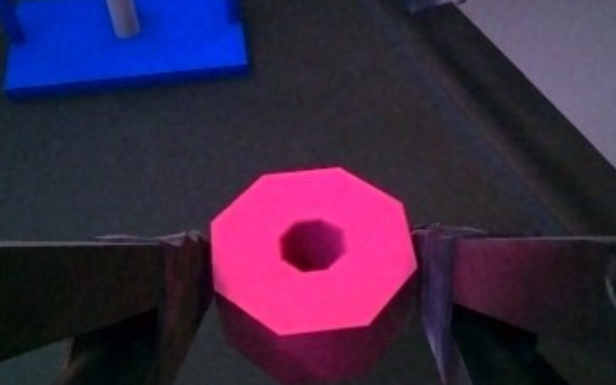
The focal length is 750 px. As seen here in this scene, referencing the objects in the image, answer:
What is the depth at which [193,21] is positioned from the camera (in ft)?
0.837

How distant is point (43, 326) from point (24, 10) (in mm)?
214

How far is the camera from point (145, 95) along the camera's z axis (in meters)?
0.240

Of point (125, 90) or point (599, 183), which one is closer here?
point (599, 183)

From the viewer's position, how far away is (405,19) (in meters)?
0.264

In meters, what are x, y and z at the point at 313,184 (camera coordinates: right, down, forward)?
(0.001, -0.001, 0.135)

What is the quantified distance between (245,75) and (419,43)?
0.061 metres

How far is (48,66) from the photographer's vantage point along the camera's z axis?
0.792 ft

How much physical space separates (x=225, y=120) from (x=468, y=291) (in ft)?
0.471

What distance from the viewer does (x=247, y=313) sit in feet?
0.387

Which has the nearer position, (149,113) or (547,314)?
(547,314)

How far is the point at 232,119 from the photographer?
23.3cm

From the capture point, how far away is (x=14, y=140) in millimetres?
228

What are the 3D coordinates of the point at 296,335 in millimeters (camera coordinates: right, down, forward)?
(-2, 22, 115)

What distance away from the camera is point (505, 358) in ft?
0.346

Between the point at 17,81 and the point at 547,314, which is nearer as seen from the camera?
the point at 547,314

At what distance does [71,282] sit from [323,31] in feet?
0.637
